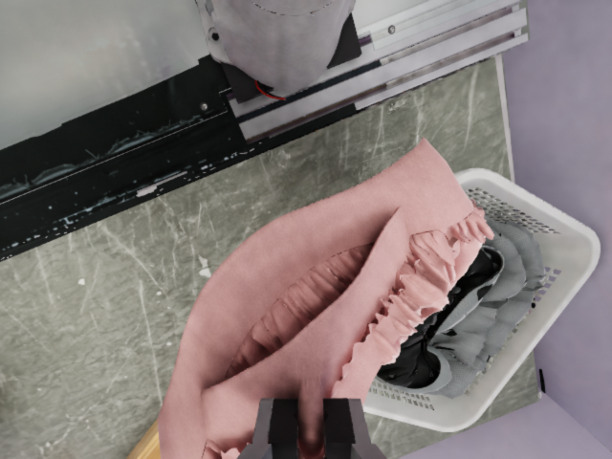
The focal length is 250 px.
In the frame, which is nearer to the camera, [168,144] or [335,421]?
[335,421]

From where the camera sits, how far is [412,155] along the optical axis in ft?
0.408

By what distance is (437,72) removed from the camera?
339 mm

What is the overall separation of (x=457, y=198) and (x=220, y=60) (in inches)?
12.24

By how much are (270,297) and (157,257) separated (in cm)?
31.9

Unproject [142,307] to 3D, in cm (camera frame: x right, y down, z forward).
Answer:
(-25.6, 12.3, 38.7)

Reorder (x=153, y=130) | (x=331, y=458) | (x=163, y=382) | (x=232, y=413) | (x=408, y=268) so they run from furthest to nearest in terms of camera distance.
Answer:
(x=163, y=382)
(x=153, y=130)
(x=408, y=268)
(x=232, y=413)
(x=331, y=458)

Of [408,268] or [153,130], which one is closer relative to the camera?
[408,268]

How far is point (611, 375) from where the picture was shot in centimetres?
38.8

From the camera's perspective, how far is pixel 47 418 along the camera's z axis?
0.423 meters

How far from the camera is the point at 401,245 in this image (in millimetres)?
132

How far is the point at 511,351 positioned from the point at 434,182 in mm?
421

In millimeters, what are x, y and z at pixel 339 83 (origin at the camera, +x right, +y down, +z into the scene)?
(45, -195, 330)

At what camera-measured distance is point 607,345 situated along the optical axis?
1.235 feet

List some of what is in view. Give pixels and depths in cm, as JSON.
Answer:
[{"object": "pink skirt", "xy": [318, 298], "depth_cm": 12.9}]

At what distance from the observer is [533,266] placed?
340 millimetres

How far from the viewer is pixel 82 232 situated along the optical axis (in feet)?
1.137

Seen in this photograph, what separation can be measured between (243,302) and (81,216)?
362mm
